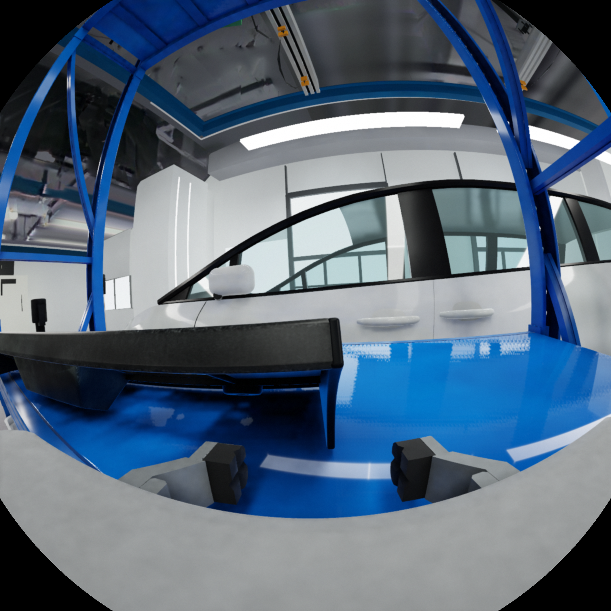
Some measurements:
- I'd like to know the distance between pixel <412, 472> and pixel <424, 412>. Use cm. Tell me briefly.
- The Euclidean distance from pixel <412, 472> to pixel <424, 412> measures 10.8 cm.
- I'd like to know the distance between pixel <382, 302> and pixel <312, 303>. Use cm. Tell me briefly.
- The Euclidean distance from pixel <382, 302> to pixel <312, 303> measures 26.8 cm.
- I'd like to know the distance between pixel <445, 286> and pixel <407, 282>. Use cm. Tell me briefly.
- The Euclidean distance from pixel <445, 286> to pixel <407, 282> measures 15.1 cm.
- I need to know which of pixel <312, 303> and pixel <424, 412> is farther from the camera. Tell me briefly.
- In this photo, of pixel <312, 303> and pixel <424, 412>, the more distant one is pixel <312, 303>.
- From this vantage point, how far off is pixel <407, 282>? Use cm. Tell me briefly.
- Looking through the camera, pixel <407, 282> is about 90.2 cm away.
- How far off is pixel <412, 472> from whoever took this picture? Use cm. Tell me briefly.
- Measured from the camera, pixel <412, 472> is 6.0 cm away.
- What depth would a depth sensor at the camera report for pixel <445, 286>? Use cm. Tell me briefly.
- The camera is separated from pixel <445, 286> by 84.3 cm.
